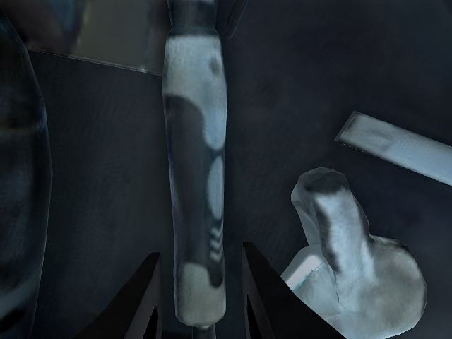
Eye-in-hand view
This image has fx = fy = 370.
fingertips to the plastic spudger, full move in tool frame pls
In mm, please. 54 mm right, 33 mm up, 9 mm forward
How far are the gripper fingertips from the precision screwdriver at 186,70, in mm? 57 mm
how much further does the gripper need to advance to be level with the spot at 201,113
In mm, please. 6 mm
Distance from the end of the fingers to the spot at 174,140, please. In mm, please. 39 mm
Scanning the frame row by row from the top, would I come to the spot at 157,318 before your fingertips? no
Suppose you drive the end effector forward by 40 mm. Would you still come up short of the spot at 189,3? no
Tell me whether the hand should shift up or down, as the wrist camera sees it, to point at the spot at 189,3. up
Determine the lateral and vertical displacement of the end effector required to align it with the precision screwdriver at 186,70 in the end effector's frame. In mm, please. 2 mm left, 56 mm up
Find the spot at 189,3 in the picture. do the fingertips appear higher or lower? lower
